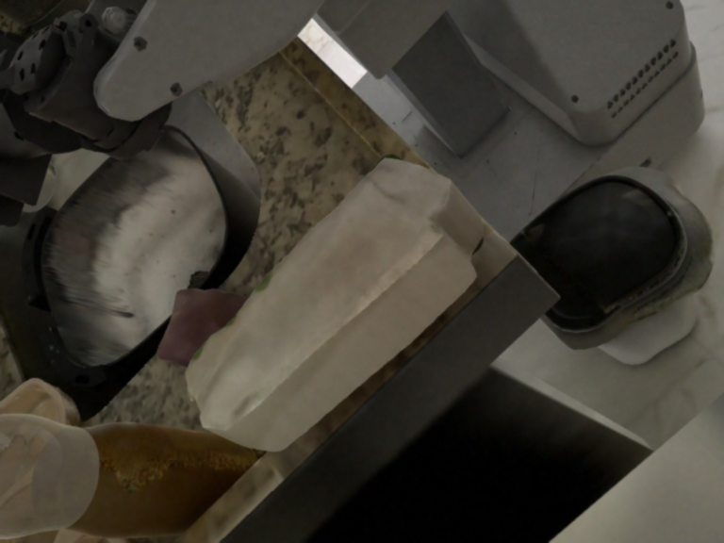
From where the picture was taken, the spot at (562, 121) is about 43.8 inches away.
The distance between the lens and the spot at (330, 257) is 14.2 inches.
The camera is separated from the white folded cloth at (396, 221) by 13.7 inches.
How much farther the spot at (518, 136) is than the spot at (692, 258) from the camera: 12.3 inches.
As the crow flies, the white folded cloth at (396, 221) to the spot at (518, 136) is 35.5 inches.
Out of the spot at (372, 106) and the spot at (587, 438), the one further from the camera is the spot at (372, 106).
